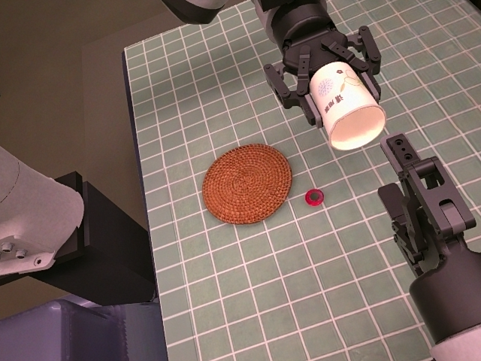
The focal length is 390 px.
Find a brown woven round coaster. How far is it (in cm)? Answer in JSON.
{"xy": [249, 174], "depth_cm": 66.2}
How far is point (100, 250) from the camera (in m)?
0.71
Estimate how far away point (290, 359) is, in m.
0.51
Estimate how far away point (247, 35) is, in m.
0.85
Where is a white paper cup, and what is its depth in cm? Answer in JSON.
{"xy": [346, 92], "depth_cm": 41.0}
